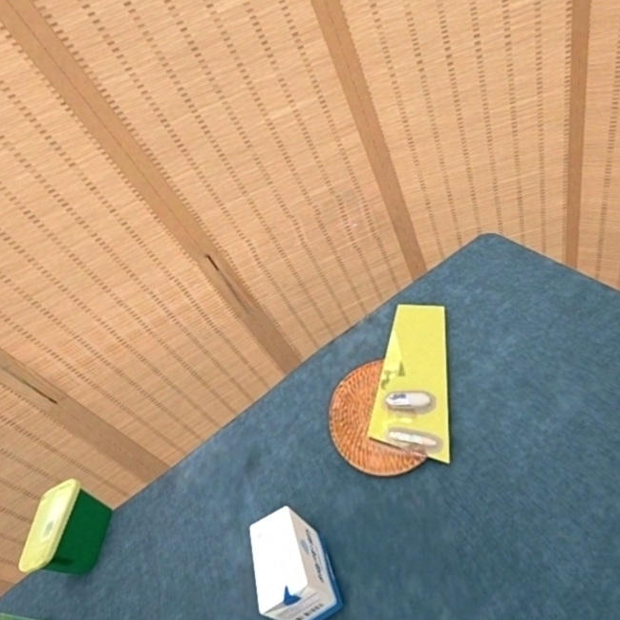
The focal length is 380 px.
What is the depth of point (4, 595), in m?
0.48
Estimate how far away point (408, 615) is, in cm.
35.9
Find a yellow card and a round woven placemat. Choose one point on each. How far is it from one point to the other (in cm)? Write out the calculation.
Yellow card: at (409, 389), depth ≈ 51.5 cm
Round woven placemat: at (356, 448), depth ≈ 48.1 cm
Difference across the image ≈ 9.5 cm
Depth difference = 51.5 - 48.1 = 3.4 cm
Distance = sqrt(difference across the image^2 + depth difference^2) = sqrt(9.5^2 + 3.4^2) = 10.1 cm
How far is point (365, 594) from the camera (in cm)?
37.9
